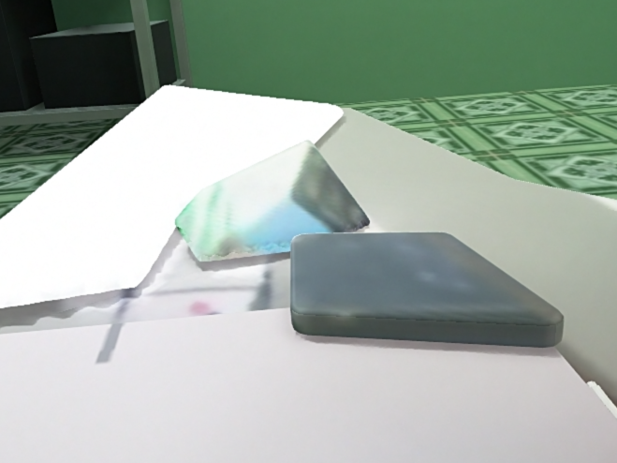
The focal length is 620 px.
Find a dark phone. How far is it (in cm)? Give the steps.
Pixel: (374, 289)
Opposite edges: (290, 279), (532, 292)
Size in the image = sqrt((532 - 290)^2 + (292 - 279)^2) = 242 px
Actual size: about 10.1 cm
Depth = focal length * actual size / size in the image = 620 * 10.1 / 242 = 25.9 cm
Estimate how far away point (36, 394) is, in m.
0.226
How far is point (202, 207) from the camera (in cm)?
38.4
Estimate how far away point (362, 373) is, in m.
0.224
